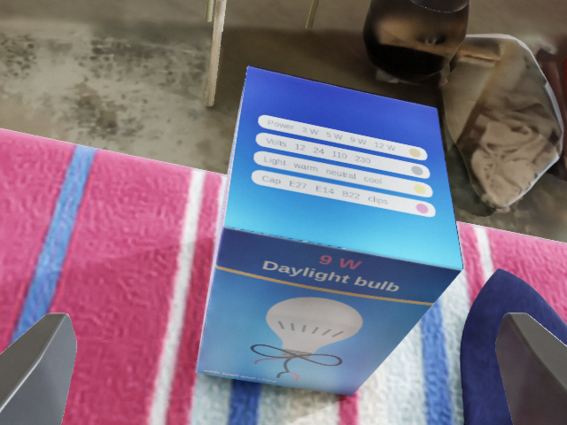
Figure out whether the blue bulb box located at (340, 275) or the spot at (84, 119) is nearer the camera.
The blue bulb box located at (340, 275).
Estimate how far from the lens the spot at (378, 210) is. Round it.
Around 17 cm.
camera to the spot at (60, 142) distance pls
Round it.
Around 30 cm.
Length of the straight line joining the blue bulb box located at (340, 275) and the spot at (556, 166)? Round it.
Around 149 cm.
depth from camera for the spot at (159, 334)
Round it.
Around 25 cm.
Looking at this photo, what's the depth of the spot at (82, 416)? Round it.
Around 23 cm.
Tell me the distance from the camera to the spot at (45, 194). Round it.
Around 28 cm.
